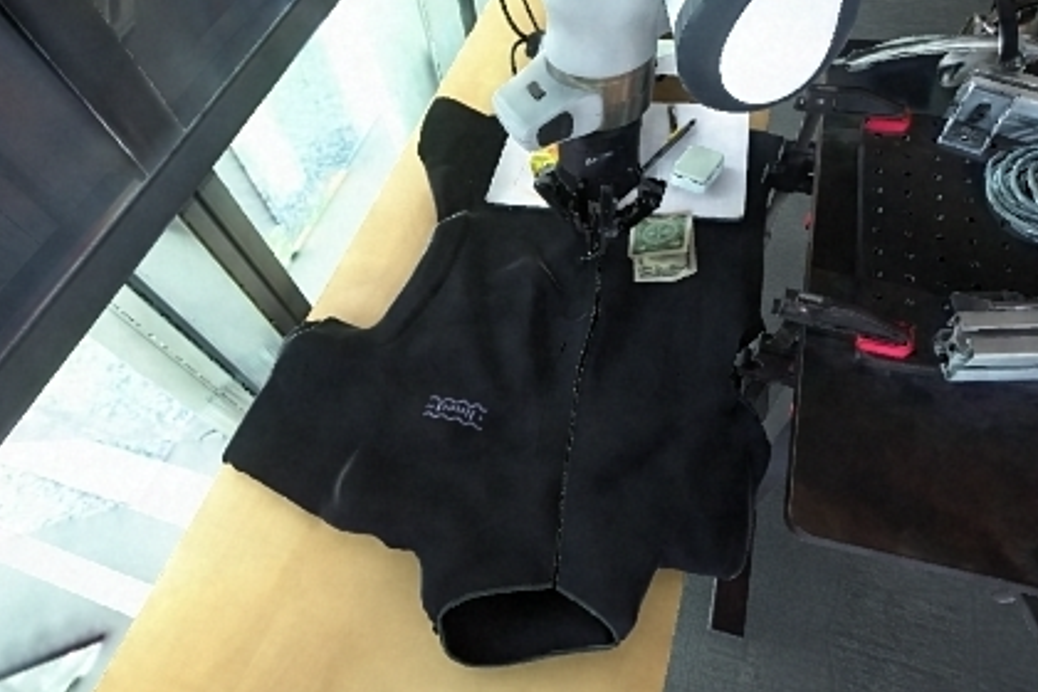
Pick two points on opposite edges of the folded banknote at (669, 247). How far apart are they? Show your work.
Real size ≈ 7.1 cm
Opposite edges: (628, 251), (693, 246)
Size in the image = √((693 − 628)² + (251 − 246)²) = 65 px
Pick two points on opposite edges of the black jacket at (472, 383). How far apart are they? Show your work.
Real size ≈ 48.5 cm
Opposite edges: (274, 363), (755, 412)
Size in the image = √((755 − 274)² + (412 − 363)²) = 483 px
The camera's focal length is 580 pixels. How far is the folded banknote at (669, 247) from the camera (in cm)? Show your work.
Distance = focal length × real size / size in the image = 580 × 7.1 / 65 = 63.4 cm
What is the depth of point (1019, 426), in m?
0.435
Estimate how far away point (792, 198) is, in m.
1.582
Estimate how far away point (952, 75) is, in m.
0.595
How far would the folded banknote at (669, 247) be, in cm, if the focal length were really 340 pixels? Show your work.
Distance = focal length × real size / size in the image = 340 × 7.1 / 65 = 37.1 cm
